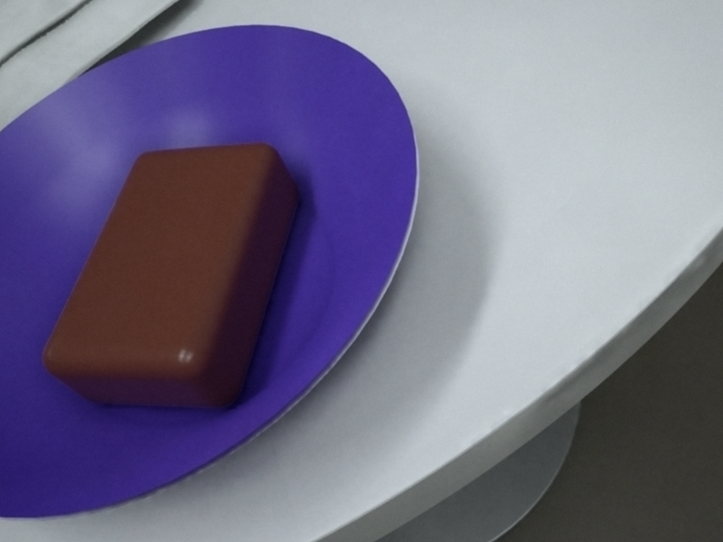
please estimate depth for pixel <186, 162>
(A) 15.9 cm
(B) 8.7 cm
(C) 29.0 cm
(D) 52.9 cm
C
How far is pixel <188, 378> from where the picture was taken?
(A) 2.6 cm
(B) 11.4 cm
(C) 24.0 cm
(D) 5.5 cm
C
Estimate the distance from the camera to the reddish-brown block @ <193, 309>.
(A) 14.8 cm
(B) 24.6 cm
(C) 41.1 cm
B
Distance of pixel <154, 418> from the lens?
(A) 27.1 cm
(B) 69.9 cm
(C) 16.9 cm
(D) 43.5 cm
A
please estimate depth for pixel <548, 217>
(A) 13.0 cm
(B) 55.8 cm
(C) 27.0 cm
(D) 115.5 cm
C
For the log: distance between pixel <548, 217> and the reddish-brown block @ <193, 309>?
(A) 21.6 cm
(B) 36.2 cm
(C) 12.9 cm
C
